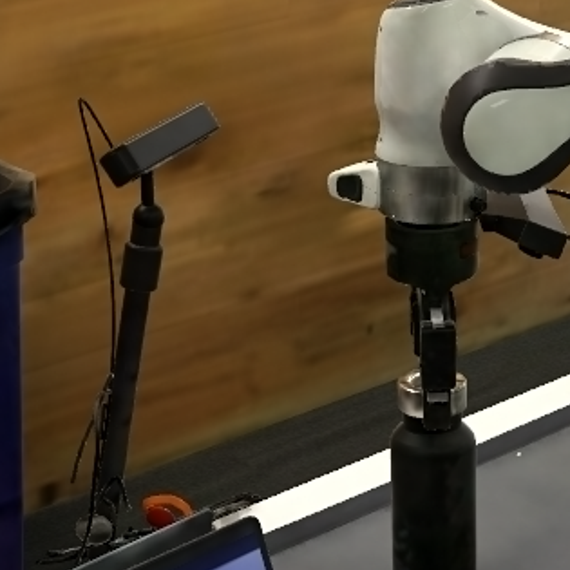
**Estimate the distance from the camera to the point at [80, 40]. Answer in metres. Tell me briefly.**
The point at [80, 40] sits 3.49 m from the camera.

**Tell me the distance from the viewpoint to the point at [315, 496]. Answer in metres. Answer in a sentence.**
From the viewpoint of this photo, the point at [315, 496] is 2.07 m away.

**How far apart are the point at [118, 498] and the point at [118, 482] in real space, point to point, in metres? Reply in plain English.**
Straight-line distance, the point at [118, 498] to the point at [118, 482]: 0.06 m.

